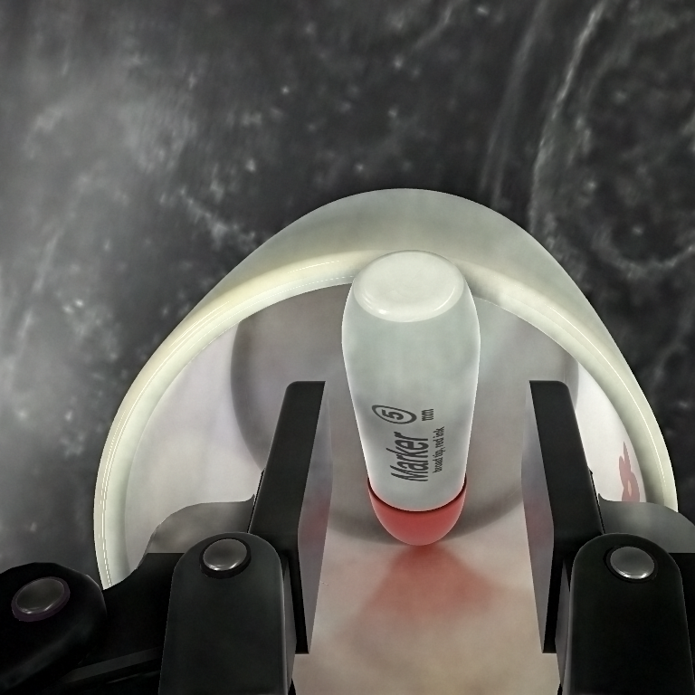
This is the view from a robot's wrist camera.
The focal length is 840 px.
<question>gripper pushed 150 millimetres where it points... still short of the point at (690, 446)?</question>
<answer>no</answer>
<question>need to line up on the point at (690, 446), how much each way
Tell me briefly.</question>
<answer>Translate 74 millimetres to the right and 58 millimetres down.</answer>
<question>140 millimetres forward along the gripper axis — would that still leave it short of the point at (685, 401)?</question>
<answer>no</answer>
